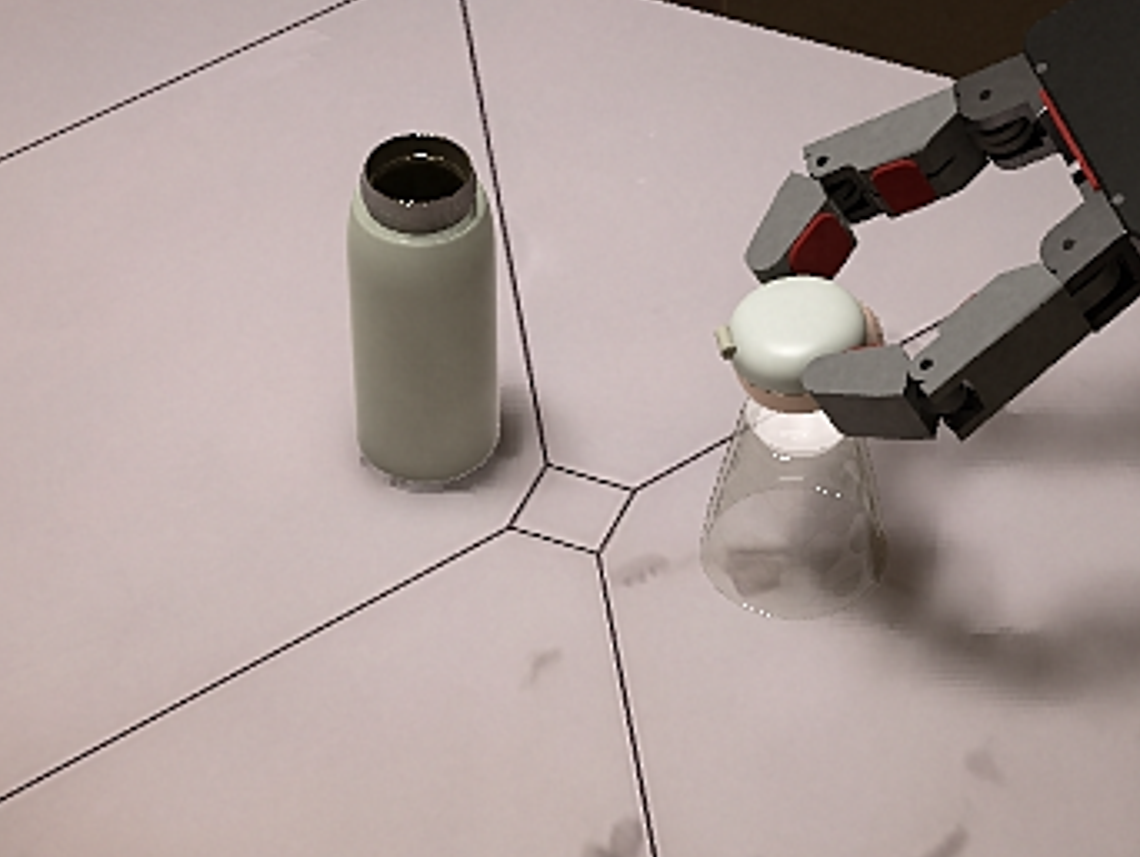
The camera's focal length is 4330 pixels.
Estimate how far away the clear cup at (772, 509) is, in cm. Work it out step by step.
Actual size: about 8.0 cm
Opposite edges: (710, 497), (886, 532)
Size in pixels = sqrt((886 - 710)^2 + (532 - 497)^2) = 179 px
Distance = focal length * actual size / size in pixels = 4330 * 8.0 / 179 = 193.5 cm
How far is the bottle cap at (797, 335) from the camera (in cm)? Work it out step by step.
Actual size: about 6.0 cm
Opposite edges: (747, 389), (842, 288)
Size in pixels = sqrt((842 - 747)^2 + (389 - 288)^2) = 139 px
Distance = focal length * actual size / size in pixels = 4330 * 6.0 / 139 = 186.9 cm
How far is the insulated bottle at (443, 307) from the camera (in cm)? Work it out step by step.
Actual size: about 6.4 cm
Opposite edges: (350, 310), (496, 306)
Size in pixels = sqrt((496 - 350)^2 + (310 - 306)^2) = 146 px
Distance = focal length * actual size / size in pixels = 4330 * 6.4 / 146 = 189.8 cm
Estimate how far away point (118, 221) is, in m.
2.088
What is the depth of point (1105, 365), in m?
2.040
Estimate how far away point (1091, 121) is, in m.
1.822
